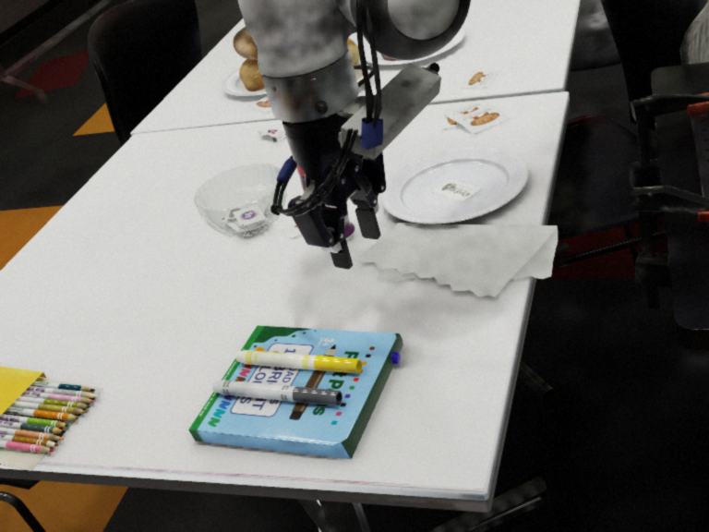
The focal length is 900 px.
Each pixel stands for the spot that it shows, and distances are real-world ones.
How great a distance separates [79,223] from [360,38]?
0.744 meters

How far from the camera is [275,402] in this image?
0.865m

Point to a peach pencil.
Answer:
(17, 431)

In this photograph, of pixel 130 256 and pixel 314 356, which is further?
pixel 130 256

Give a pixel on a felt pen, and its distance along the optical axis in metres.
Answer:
(236, 390), 0.877 metres

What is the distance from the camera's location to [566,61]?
1411 millimetres

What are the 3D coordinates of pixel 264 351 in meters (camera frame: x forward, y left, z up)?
(0.916, 0.092, -0.087)

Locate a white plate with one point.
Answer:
(408, 202)

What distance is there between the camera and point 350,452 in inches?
31.70

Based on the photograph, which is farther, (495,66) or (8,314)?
(495,66)

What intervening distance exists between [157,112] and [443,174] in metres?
0.678

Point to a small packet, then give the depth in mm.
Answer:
(495, 116), 1296 mm

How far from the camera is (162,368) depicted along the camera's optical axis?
98.8 centimetres

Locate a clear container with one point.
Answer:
(240, 186)

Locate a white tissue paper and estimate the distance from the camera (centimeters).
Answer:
(501, 250), 101.5 centimeters

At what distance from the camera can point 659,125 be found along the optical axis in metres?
1.160

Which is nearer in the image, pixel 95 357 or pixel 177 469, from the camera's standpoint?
pixel 177 469

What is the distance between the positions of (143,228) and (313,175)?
468 millimetres

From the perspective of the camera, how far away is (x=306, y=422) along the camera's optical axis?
83.2 centimetres

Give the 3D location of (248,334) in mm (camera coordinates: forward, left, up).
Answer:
(1002, 118, -77)

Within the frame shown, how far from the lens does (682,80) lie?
4.093 ft

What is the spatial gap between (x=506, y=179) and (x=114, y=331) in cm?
52.0

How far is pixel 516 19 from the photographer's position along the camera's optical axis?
5.282 ft
